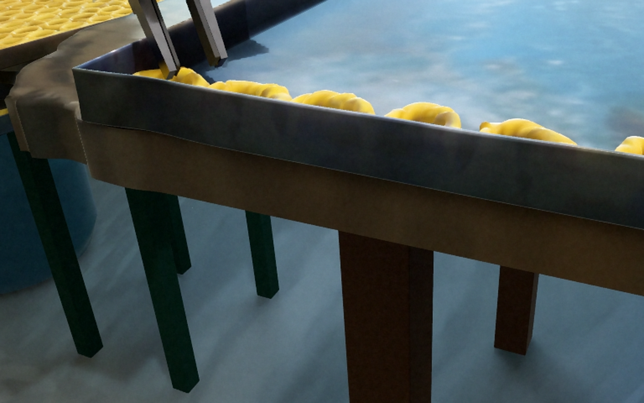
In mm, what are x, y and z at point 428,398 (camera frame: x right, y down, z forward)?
(136, 250, 870)

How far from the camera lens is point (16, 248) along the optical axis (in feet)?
6.605

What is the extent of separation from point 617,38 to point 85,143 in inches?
13.17

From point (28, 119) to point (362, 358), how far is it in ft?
1.622

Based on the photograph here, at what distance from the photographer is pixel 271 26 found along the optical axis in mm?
512

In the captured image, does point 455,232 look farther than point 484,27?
No

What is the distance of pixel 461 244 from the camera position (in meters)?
0.308

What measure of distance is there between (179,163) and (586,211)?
20.9 cm

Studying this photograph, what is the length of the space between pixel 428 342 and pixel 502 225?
549 mm

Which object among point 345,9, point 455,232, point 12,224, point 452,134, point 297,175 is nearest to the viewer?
point 452,134

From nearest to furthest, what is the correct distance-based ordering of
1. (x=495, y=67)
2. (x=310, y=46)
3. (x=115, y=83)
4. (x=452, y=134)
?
(x=452, y=134) → (x=115, y=83) → (x=495, y=67) → (x=310, y=46)

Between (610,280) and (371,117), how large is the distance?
0.120m

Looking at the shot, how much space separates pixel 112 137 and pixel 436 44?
215 mm

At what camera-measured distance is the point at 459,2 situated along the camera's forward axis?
1.761ft

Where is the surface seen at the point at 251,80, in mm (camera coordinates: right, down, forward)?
(-42, -73, 415)

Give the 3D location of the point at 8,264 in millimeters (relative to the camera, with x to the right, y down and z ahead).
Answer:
(-927, 187, 2023)

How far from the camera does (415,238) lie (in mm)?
318

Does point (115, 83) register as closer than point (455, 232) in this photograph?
No

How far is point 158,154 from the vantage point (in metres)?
0.371

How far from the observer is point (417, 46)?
0.449 metres

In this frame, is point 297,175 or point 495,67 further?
point 495,67

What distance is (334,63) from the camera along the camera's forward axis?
43.1 cm

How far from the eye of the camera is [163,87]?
34.1 cm
